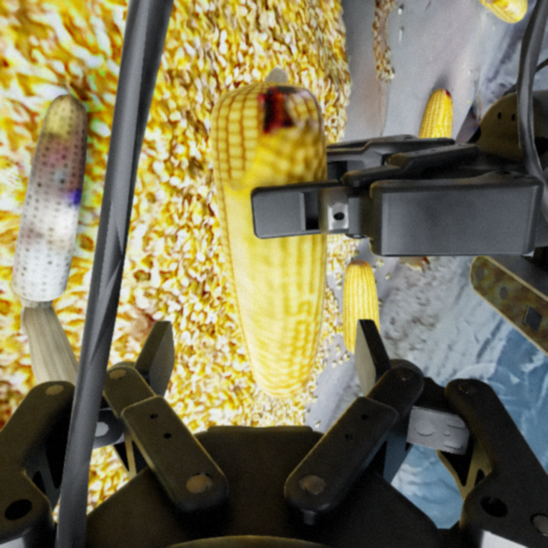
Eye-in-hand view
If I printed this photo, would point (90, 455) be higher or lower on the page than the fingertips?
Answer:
lower
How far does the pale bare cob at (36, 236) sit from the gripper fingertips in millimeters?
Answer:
159 millimeters
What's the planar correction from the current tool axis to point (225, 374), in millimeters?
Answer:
45 millimeters left and 182 millimeters down
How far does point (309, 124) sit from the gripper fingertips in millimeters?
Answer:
88 millimeters
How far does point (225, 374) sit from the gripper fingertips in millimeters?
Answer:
290 millimeters
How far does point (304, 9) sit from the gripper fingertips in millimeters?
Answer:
366 millimeters
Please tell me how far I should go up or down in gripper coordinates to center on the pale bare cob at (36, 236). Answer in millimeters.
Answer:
13 millimeters up
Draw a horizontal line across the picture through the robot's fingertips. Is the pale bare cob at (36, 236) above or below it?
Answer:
above
